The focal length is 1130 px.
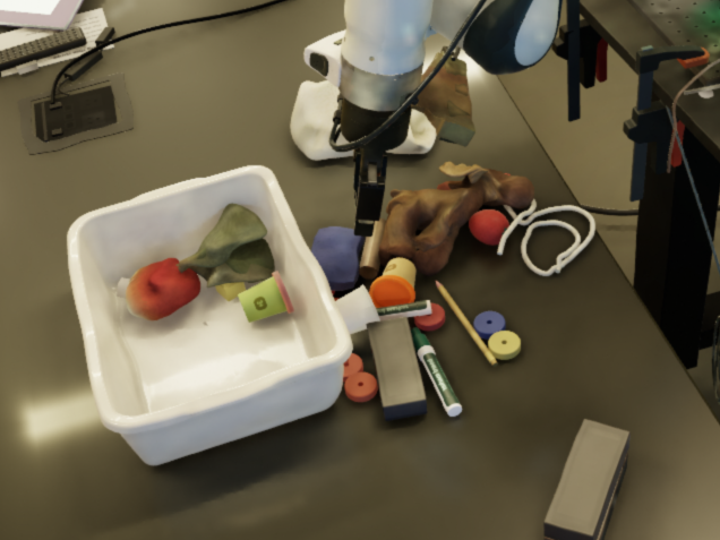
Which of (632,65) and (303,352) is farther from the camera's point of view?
(632,65)

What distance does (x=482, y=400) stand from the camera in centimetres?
124.7

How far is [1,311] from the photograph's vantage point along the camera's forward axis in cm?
144.1

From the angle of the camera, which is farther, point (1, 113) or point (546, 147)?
point (546, 147)

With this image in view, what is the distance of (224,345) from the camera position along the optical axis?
4.418ft

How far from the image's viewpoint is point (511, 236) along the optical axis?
142.9cm

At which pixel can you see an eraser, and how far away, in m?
(592,461), 1.111 m

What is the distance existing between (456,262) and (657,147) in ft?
1.131

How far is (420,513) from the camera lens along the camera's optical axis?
1152mm

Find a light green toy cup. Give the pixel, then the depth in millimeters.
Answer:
[270, 297], 1342 millimeters

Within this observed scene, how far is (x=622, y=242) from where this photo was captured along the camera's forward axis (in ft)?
7.986

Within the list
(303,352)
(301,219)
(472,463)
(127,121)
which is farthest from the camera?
(127,121)

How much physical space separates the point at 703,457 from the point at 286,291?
50.2 cm

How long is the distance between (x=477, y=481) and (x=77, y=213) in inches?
28.00

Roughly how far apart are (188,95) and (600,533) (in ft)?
3.189

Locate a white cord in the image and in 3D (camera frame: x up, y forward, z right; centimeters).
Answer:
(571, 251), at (2.2, 138.5, 25.9)

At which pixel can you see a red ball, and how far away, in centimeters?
[481, 229], 139.6 centimeters

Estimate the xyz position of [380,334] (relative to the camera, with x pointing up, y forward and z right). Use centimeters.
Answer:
(-7.4, 130.0, 2.4)

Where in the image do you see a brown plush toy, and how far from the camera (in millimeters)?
(419, 206), 1408 millimeters

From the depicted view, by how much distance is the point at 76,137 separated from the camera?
5.547 feet

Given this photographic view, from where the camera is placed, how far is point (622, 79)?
2.849m

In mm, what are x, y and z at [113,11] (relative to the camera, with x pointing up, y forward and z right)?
(444, 1945, -424)
